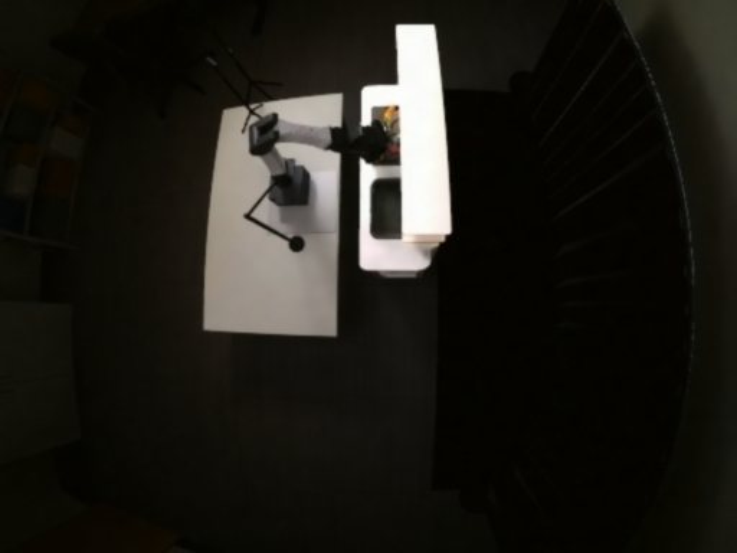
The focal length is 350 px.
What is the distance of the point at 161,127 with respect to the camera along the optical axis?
7.011 feet

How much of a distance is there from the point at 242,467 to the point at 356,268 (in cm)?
140.5

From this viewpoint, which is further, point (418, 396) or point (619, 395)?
point (418, 396)

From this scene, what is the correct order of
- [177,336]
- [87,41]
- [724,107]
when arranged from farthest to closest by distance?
[177,336] > [87,41] > [724,107]

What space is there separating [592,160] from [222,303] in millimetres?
1806

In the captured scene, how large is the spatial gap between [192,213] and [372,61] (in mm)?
1508

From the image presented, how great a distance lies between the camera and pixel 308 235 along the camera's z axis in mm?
1478

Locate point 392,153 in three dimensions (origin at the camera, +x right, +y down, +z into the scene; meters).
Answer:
(0.094, -0.485, 1.334)

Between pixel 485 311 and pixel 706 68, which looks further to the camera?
pixel 485 311

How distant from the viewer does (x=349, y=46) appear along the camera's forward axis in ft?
6.60

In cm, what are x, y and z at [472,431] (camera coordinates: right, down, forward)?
(56.3, 83.5, 172.8)

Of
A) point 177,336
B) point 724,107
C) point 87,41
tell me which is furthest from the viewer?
point 177,336

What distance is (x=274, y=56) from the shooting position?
207.2 cm

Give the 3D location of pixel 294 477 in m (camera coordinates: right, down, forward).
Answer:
(-0.436, 1.182, 1.821)

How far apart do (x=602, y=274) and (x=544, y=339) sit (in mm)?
555

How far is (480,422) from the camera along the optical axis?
1728mm

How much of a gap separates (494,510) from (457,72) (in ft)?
8.34

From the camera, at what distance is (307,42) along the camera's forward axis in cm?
205.3

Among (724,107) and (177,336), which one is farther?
(177,336)

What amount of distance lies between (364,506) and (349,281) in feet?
4.32

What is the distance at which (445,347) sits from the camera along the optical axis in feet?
5.86

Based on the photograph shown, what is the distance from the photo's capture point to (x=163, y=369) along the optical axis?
1.97m

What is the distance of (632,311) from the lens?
1005 mm
